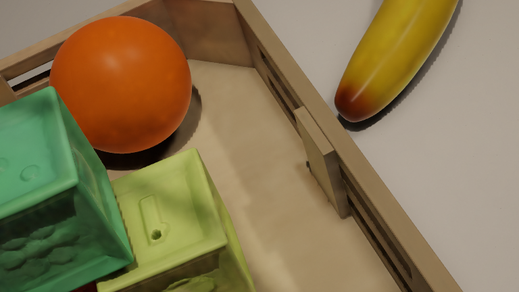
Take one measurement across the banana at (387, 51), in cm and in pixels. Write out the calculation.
True size ≈ 3.2 cm
Edges: (362, 37), (418, 69)
Apparent size = √((418 − 362)² + (69 − 37)²) = 64 px
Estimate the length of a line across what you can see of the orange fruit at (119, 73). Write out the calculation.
True size ≈ 6.8 cm
Edges: (85, 25), (166, 139)
Apparent size = √((166 − 85)² + (139 − 25)²) = 140 px
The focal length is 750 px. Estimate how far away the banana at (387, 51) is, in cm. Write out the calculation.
Distance from the camera = focal length × true size ÷ apparent size = 750 × 3.2 ÷ 64 = 37.5 cm
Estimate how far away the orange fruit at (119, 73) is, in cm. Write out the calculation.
Distance from the camera = focal length × true size ÷ apparent size = 750 × 6.8 ÷ 140 = 36.4 cm
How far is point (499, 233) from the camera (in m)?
0.324
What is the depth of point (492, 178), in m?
0.342
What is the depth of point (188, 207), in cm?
30.5
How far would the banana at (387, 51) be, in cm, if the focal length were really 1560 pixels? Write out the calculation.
Distance from the camera = focal length × true size ÷ apparent size = 1560 × 3.2 ÷ 64 = 78.0 cm
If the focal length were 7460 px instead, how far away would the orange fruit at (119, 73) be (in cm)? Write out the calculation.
Distance from the camera = focal length × true size ÷ apparent size = 7460 × 6.8 ÷ 140 = 362.3 cm
